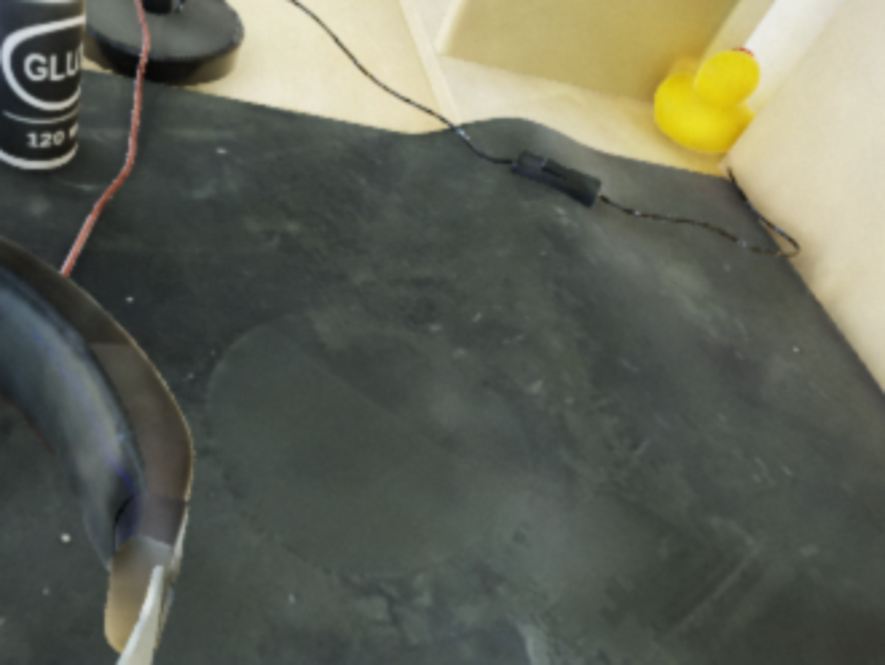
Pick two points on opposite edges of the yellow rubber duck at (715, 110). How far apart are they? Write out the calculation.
True size ≈ 6.4 cm
Edges: (697, 71), (731, 144)
Size in the image = √((731 - 697)² + (144 - 71)²) = 81 px
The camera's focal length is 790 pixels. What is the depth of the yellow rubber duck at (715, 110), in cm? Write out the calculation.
Distance from the camera = focal length · true size / size in the image = 790 · 6.4 / 81 = 62.4 cm
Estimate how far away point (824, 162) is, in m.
0.537
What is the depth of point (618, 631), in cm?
31.1
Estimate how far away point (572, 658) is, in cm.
30.4
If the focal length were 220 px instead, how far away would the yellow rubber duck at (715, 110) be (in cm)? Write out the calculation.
Distance from the camera = focal length · true size / size in the image = 220 · 6.4 / 81 = 17.4 cm
